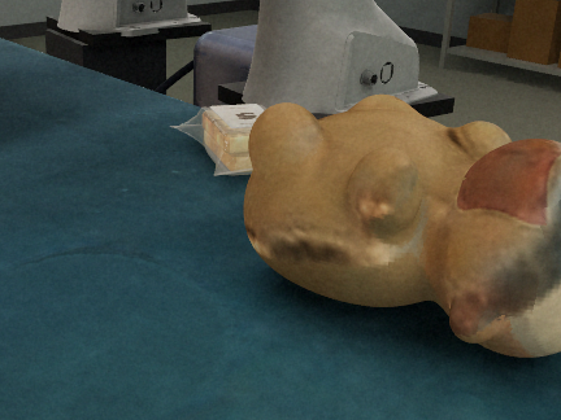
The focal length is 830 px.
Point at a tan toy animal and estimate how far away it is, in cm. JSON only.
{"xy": [468, 249], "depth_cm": 42.1}
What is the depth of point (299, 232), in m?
0.463
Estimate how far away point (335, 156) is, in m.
0.465
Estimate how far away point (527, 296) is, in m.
0.408
